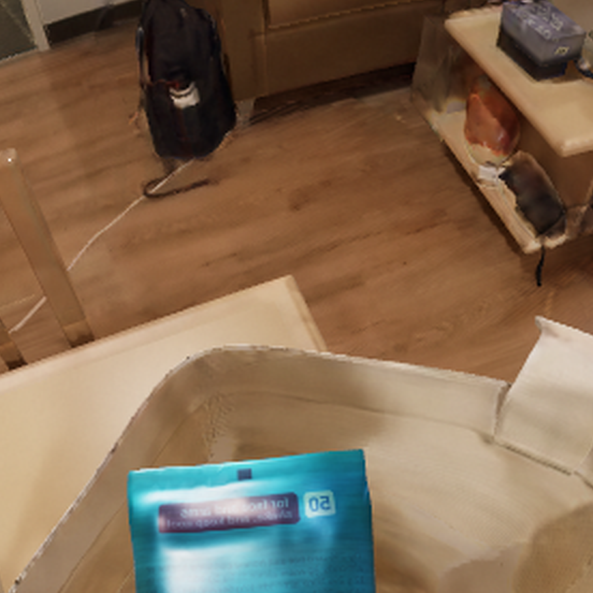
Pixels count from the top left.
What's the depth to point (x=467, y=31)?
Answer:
148.1 cm.
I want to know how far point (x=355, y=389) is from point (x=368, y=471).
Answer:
7.5 cm.
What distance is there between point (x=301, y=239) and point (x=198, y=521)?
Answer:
156.9 cm.
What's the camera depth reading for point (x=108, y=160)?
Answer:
190.5 cm.
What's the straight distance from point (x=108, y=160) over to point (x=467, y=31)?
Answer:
106.3 cm.
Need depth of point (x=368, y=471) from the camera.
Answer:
28.4 cm.
